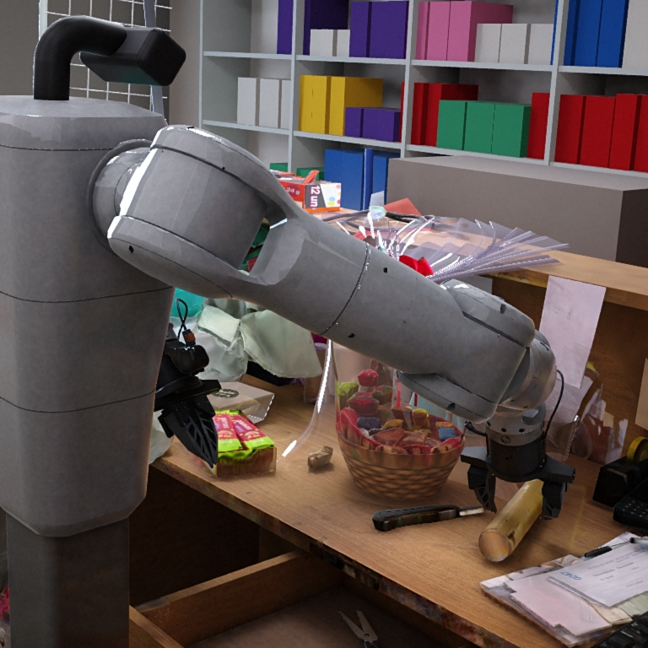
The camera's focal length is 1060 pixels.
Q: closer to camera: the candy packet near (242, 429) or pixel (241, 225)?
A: Pixel (241, 225).
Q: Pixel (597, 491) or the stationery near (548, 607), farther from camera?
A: Pixel (597, 491).
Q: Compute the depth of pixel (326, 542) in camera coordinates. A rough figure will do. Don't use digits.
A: One hundred forty centimetres.
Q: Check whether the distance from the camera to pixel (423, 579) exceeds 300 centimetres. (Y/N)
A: N.
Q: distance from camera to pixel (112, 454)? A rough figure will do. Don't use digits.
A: One hundred five centimetres.
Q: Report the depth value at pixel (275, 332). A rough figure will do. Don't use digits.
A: One hundred eighty-seven centimetres.
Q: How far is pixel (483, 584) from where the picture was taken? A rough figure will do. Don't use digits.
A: One hundred twenty-nine centimetres.
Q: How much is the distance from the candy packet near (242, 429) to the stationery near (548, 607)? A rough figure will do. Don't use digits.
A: Sixty-one centimetres.
